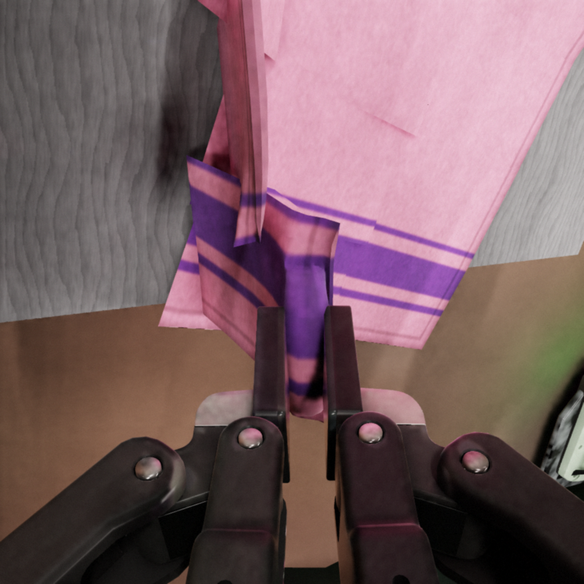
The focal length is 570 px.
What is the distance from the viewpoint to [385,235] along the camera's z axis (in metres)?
0.284

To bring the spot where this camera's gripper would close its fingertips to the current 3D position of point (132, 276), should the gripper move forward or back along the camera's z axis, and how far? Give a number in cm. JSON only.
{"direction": "forward", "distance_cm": 8.5}

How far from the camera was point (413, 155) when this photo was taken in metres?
0.270

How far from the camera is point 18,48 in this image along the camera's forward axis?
17.9cm

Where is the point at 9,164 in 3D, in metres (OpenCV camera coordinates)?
(-0.095, -0.043, 0.193)

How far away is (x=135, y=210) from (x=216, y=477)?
147 mm

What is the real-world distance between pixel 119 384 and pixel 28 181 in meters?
0.188

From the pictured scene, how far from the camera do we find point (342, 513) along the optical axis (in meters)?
0.099

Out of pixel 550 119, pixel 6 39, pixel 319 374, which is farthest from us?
pixel 550 119

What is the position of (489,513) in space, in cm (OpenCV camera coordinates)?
(3.2, 3.7, 9.4)

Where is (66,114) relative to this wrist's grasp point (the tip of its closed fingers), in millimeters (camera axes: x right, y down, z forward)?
(-80, -72, 45)

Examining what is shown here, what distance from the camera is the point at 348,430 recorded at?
0.105 meters

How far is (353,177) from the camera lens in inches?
10.04

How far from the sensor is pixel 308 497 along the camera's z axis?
511mm

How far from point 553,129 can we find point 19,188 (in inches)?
10.70

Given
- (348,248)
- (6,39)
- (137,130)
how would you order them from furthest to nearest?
(348,248), (137,130), (6,39)

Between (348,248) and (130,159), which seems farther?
(348,248)

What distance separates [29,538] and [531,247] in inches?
13.19

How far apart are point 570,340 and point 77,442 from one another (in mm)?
507

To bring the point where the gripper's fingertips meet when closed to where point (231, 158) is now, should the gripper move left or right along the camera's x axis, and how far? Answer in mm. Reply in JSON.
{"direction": "left", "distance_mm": 25}

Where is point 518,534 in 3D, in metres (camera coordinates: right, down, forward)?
(0.036, 0.039, 0.092)

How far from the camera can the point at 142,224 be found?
22.5 cm

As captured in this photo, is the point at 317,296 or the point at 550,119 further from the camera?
the point at 550,119

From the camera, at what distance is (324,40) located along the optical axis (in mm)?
218

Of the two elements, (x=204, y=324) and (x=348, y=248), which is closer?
(x=204, y=324)

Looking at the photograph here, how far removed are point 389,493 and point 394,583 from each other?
1.6 centimetres

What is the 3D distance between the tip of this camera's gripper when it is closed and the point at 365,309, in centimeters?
15.9
